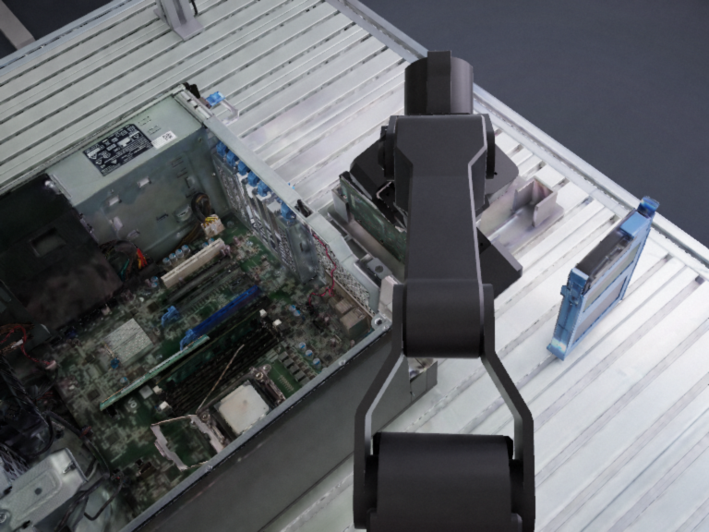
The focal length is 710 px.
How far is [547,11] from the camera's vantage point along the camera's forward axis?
2.352 m

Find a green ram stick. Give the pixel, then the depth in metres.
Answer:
[191, 346], 0.778 metres

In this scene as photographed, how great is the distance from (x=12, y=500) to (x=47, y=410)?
14.0 centimetres

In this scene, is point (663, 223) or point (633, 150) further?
point (633, 150)

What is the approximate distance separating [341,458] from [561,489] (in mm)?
220

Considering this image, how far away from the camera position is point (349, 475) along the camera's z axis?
0.727m

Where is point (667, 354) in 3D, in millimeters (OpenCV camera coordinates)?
(338, 95, 766)

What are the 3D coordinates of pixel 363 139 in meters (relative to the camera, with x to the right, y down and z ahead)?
(0.012, -0.178, 0.997)

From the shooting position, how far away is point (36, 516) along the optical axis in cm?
62.3

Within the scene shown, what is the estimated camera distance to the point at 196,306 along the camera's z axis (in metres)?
0.825

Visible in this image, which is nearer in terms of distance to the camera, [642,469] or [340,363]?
[340,363]

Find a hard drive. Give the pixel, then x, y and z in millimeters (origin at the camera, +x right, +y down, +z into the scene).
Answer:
(613, 254), at (242, -11, 664)

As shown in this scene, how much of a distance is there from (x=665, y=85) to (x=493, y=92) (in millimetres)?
506

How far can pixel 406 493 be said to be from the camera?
316 millimetres

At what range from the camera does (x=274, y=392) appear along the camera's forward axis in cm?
75.4

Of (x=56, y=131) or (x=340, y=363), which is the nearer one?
(x=340, y=363)

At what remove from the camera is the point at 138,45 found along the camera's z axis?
113.7 centimetres

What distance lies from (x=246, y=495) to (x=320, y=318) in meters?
0.235

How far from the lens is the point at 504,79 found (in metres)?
2.195
